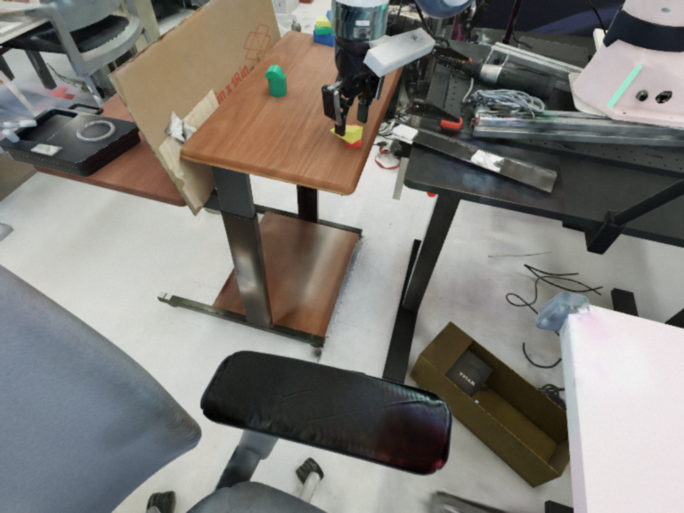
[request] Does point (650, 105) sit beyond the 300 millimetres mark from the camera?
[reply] yes
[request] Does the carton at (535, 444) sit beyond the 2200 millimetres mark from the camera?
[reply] no
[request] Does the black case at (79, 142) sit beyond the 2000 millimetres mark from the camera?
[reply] no
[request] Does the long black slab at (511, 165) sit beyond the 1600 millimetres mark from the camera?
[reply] no
